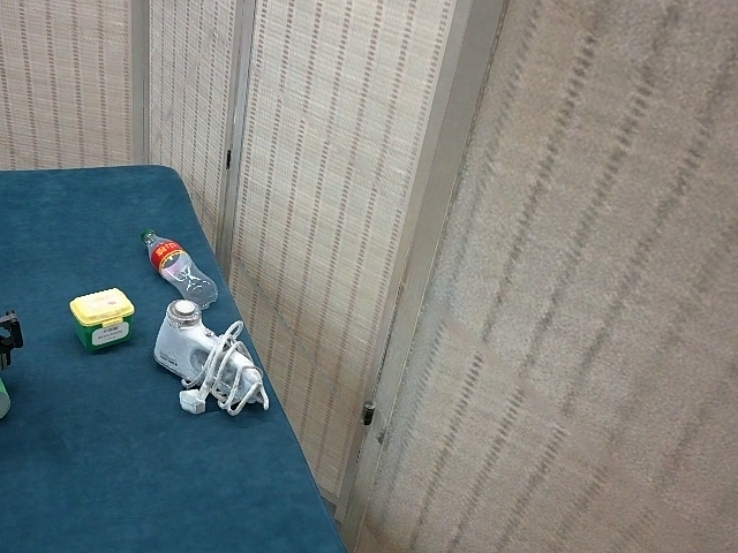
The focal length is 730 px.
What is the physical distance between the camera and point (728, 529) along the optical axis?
0.856 metres

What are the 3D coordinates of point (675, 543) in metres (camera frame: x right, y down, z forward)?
(0.378, 0.329, 0.898)

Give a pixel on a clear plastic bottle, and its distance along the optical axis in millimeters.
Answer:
(200,287), 1308 millimeters

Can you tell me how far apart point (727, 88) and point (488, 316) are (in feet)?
1.178

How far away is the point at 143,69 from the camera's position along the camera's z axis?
1898mm

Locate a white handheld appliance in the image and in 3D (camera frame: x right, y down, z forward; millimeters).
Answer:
(205,354), at (-265, 126, 1182)

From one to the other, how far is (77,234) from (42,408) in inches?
19.50

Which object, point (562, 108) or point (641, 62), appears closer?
point (641, 62)

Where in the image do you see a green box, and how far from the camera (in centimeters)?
[96,338], 119.3 centimeters

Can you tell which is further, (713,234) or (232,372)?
(232,372)

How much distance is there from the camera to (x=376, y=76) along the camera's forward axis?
1.341m

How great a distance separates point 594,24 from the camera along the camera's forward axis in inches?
27.21

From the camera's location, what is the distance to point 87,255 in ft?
4.683

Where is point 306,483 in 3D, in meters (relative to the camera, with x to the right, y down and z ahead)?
(-0.091, 0.300, 1.054)

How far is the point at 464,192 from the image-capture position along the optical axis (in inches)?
32.54

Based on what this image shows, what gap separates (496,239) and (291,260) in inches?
34.39

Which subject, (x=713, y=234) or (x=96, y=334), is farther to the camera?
(x=96, y=334)

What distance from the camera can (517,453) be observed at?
3.118 feet

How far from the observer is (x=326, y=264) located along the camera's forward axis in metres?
1.588

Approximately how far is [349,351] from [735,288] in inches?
40.02
